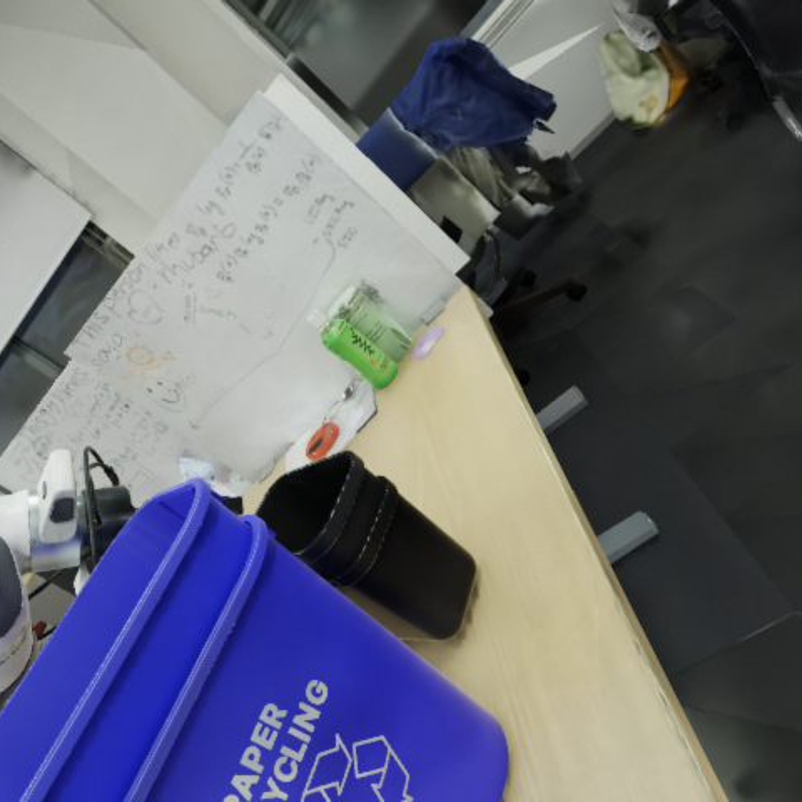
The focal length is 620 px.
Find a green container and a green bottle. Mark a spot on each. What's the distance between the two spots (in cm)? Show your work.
Green container: at (381, 326), depth ~ 125.2 cm
Green bottle: at (335, 329), depth ~ 119.9 cm
Difference across the image ~ 9.6 cm
Depth difference = 125.2 - 119.9 = 5.3 cm
Total distance = sqrt(difference across the image**2 + depth difference**2) = sqrt(9.6**2 + 5.3**2) = 11.0 cm
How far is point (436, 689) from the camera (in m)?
0.511
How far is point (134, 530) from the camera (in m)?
0.576
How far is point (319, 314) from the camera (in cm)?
120.2
